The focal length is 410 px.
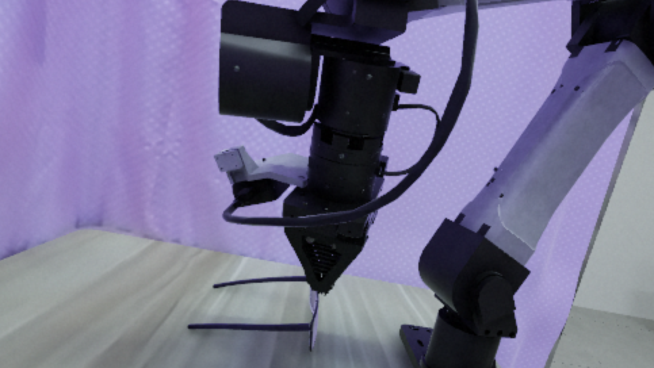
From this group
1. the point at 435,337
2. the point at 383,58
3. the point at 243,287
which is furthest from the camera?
the point at 243,287

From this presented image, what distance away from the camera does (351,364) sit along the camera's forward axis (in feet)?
1.278

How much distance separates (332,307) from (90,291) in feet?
0.900

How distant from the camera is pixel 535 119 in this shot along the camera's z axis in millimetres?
371

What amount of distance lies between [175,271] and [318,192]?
0.306m

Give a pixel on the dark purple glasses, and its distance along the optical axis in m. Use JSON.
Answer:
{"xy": [313, 296], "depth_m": 0.503}

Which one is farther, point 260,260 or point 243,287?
point 260,260

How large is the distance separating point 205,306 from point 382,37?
337 millimetres

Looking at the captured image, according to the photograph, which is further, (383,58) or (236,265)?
(236,265)

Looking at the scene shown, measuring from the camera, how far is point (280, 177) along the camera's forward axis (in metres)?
0.337

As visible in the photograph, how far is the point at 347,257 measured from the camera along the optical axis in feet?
1.091

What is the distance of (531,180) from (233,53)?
0.252 m

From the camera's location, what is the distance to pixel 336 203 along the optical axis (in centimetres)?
32.3

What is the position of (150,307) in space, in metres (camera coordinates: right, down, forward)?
(-0.184, 0.136, 0.430)

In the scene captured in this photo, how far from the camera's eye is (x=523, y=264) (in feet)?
1.119

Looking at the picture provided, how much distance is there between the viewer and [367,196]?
333mm

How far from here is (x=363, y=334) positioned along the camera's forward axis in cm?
45.8

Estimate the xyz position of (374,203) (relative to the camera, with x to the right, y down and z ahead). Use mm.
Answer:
(27, 13, 224)
